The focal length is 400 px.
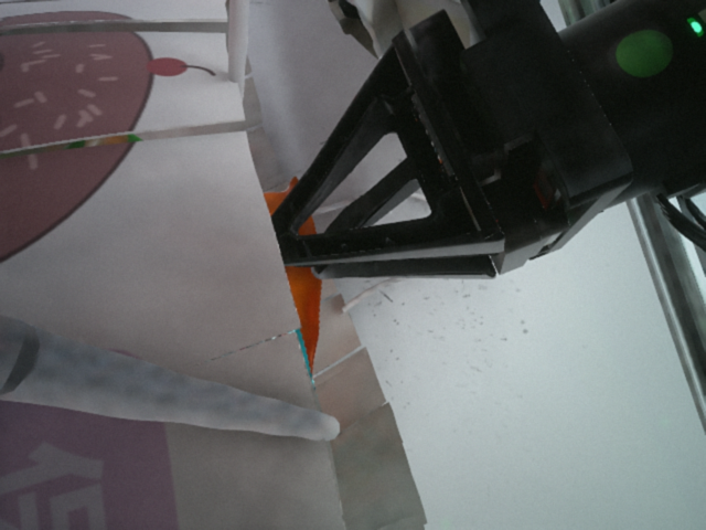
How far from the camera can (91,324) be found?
2.53 inches

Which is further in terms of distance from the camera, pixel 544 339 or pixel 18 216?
pixel 544 339

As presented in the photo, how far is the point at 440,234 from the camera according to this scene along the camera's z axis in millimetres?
122

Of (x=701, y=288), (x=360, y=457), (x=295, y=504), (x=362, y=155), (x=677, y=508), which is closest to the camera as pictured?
(x=295, y=504)

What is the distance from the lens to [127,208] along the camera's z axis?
0.071 m

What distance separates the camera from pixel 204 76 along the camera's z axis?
0.085 meters

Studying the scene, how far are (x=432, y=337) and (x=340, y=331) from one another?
7.5 centimetres

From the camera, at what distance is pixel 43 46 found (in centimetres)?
8.6

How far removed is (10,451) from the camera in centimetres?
6.1

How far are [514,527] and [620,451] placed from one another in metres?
0.090

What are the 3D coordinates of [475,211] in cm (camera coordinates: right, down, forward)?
(3.1, -1.3, 10.0)

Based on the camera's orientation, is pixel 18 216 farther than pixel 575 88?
No

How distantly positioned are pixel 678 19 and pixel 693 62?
12mm

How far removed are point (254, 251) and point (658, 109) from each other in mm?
113

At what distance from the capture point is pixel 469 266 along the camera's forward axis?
0.529 feet

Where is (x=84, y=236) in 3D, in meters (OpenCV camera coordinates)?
(-0.046, -0.005, 0.069)

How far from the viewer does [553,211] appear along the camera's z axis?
11.0 centimetres

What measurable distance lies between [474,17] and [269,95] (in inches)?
8.94

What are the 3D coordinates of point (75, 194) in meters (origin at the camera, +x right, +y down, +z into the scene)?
(-0.050, -0.013, 0.071)

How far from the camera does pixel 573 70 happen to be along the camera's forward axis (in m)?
0.090

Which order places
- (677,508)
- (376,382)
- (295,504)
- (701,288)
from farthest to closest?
1. (701,288)
2. (677,508)
3. (376,382)
4. (295,504)

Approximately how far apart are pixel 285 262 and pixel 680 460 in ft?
1.027

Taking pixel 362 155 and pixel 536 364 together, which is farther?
pixel 536 364
